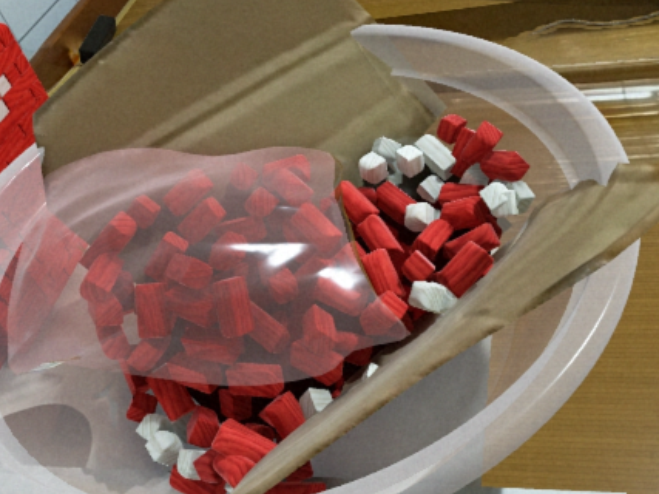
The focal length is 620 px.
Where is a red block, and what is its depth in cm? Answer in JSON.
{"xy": [513, 170], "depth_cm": 18.8}
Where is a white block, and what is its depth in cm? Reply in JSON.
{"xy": [383, 147], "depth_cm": 21.1}
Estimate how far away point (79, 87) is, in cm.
20.3
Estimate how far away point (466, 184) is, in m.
0.20
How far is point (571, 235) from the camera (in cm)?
14.3
